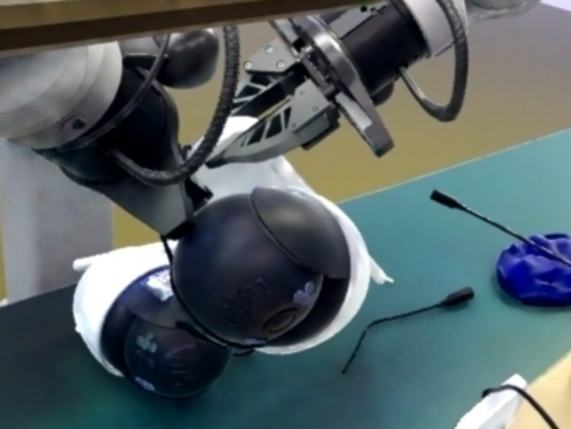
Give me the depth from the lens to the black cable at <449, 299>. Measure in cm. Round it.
roughly 74 cm

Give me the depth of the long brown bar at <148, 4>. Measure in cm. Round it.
roughly 10 cm

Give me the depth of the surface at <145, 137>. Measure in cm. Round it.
roughly 37 cm

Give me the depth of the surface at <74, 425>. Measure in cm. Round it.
roughly 56 cm

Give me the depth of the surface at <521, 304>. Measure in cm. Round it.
roughly 77 cm

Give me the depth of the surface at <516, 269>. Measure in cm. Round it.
roughly 79 cm

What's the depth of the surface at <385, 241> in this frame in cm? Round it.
roughly 86 cm

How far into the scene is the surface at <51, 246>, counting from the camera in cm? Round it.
roughly 75 cm

